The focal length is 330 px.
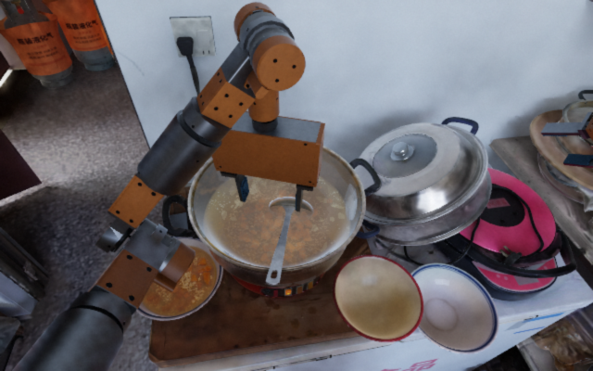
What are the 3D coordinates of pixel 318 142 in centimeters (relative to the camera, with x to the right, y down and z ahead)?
(2.8, -5.5, 42.3)

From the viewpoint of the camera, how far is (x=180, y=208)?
2.952 feet

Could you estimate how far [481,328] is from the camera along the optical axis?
28.69 inches

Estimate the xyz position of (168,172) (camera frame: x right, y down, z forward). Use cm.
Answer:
(-14.1, -1.4, 36.3)

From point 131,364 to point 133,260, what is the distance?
1332 millimetres

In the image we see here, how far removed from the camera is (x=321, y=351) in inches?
28.08

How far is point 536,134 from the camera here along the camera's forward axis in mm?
1042

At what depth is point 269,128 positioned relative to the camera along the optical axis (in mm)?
429

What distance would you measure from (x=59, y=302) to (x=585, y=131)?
200.8cm

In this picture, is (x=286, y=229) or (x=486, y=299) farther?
(x=486, y=299)

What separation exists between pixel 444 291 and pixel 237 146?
25.35 inches

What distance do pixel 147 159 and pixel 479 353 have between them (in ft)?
3.96

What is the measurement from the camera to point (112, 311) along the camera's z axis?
324 mm

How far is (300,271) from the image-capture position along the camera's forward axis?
1.876 ft

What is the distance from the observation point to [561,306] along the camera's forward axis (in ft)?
2.65

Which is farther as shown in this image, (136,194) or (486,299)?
(486,299)

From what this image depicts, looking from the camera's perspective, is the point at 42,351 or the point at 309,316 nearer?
the point at 42,351

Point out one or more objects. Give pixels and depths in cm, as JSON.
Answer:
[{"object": "steamer pot lid", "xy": [421, 185], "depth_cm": 73.3}, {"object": "bowl", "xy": [372, 290], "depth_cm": 75.3}, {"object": "covered steel steamer pot", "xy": [461, 221], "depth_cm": 75.4}, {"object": "white wall socket", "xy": [187, 29], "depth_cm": 73.0}, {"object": "grey metal ladle", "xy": [284, 206], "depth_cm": 70.5}]
